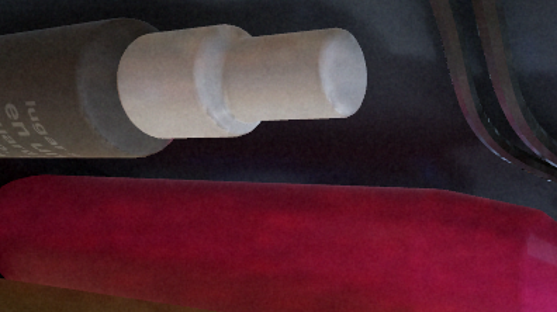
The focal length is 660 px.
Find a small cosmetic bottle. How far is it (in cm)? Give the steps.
Location: (7, 86)
Edge pixels: (27, 31), (27, 157)
Apparent size = 157 - 31 = 126 px
Actual size ≈ 3.1 cm
Distance = focal length × actual size / apparent size = 660 × 3.1 / 126 = 16.2 cm
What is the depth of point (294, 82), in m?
0.121
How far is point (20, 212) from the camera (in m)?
0.226
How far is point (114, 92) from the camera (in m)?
0.139
